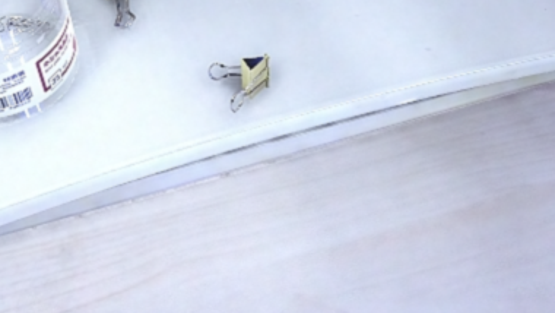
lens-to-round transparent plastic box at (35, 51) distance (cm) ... 43.0
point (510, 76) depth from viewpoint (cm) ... 50.4
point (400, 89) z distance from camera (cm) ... 48.2
